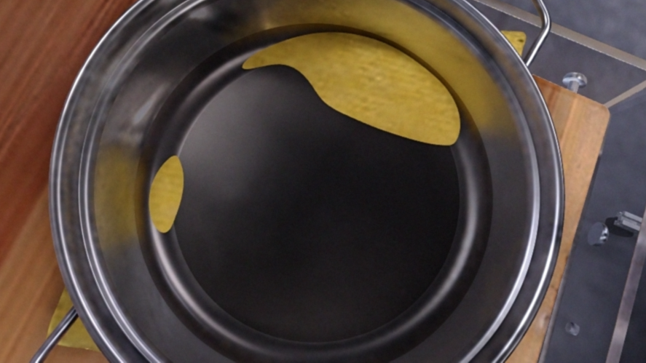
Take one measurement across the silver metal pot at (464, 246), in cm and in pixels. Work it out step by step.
Real size ≈ 10.0 cm
Edges: (50, 153), (561, 153)
Size in pixels = 561 - 50 = 511 px
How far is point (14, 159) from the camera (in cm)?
12.6
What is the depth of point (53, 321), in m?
0.111
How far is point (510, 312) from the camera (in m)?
0.095
